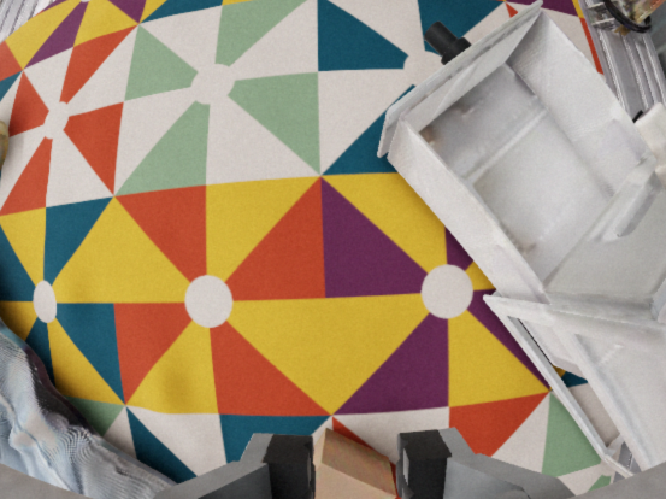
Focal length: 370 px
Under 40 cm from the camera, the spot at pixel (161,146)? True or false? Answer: true
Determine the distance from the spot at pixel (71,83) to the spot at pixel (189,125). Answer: around 18 cm
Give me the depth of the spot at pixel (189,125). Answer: around 29 cm
